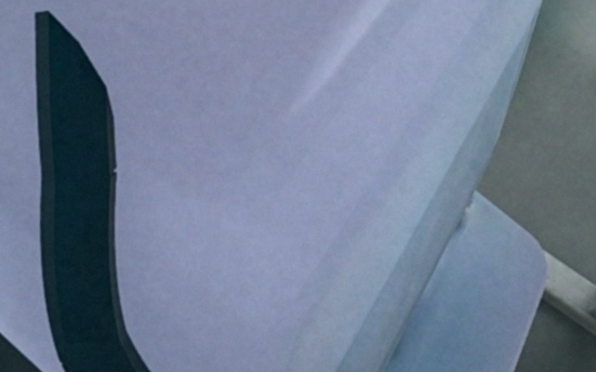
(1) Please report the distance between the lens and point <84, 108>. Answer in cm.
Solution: 11.3
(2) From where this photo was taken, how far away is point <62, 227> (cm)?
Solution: 11.6
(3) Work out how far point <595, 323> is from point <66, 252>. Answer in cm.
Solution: 106.4
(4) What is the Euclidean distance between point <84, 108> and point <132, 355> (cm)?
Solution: 5.6
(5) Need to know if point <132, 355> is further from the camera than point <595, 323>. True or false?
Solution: False
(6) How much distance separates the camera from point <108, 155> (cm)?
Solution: 11.8
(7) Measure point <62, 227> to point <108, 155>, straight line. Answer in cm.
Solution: 1.7
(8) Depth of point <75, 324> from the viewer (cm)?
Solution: 12.1
